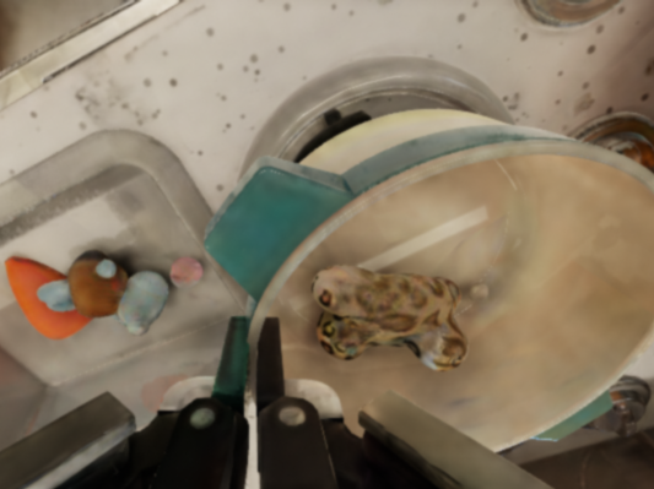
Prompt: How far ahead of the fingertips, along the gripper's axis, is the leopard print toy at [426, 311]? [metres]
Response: 0.025 metres.

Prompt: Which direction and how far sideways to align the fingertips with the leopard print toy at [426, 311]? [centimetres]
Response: Right 6.3 centimetres.

